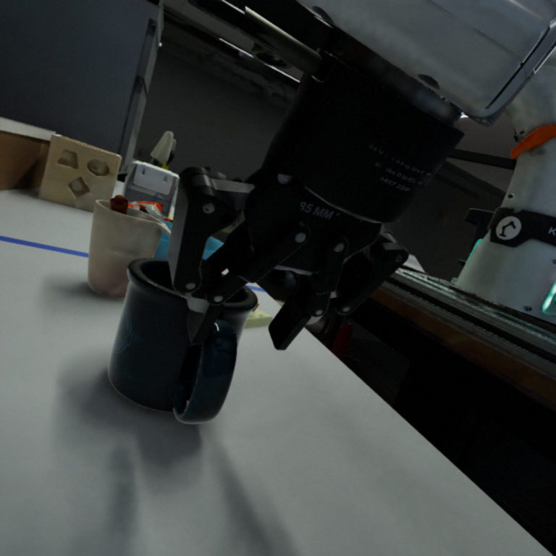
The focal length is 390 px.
Prompt: How far does the camera sit from the wooden shape sorter box seen at (74, 177)? A rough figure will do. Write numbers in words.
Response: eighty-five centimetres

Prompt: How far does the camera sit from pixel (338, 177)? A rough figure will do. Write numbers in words.
Response: sixteen centimetres

Prompt: How far does the camera sit from pixel (471, 87)? A rough figure will do. Write numbers in words.
Response: nine centimetres

Prompt: How far does the camera sit from pixel (318, 245)? A rough figure will do. Write numbers in words.
Response: twenty-one centimetres

Prompt: How far does the camera sit from pixel (383, 116)? A rough figure will do. Write numbers in words.
Response: fourteen centimetres

Prompt: How far does the camera sit from pixel (217, 376)? A rough figure will do. Write numbers in words.
Response: twenty-five centimetres

